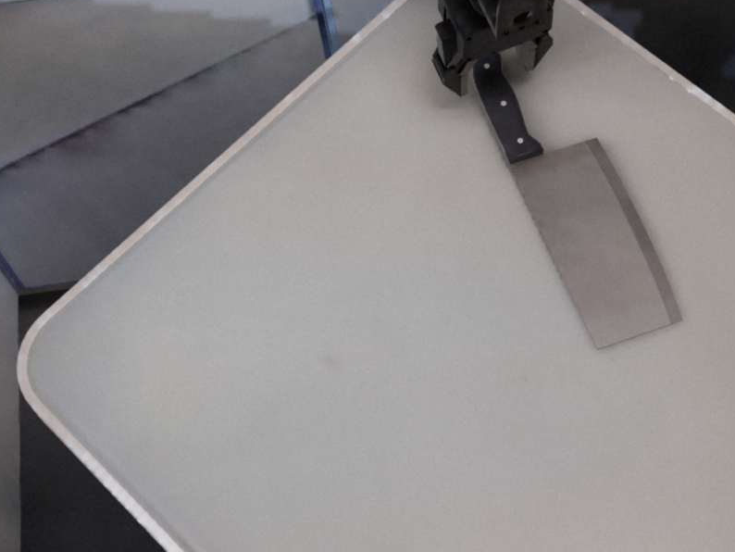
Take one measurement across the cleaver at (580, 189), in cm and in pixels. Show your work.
Physical span ~ 8.3 cm
Opposite edges: (532, 212), (617, 172)
Span in the image = sqrt((617 - 532)**2 + (212 - 172)**2) = 94 px
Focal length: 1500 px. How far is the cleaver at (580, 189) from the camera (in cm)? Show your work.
Depth = focal length * physical span / span in the image = 1500 * 8.3 / 94 = 132.4 cm
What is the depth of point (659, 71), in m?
1.340
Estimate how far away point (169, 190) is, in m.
1.764
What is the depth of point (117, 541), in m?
1.908
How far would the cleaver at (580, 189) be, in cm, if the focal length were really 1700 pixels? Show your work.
Depth = focal length * physical span / span in the image = 1700 * 8.3 / 94 = 150.1 cm
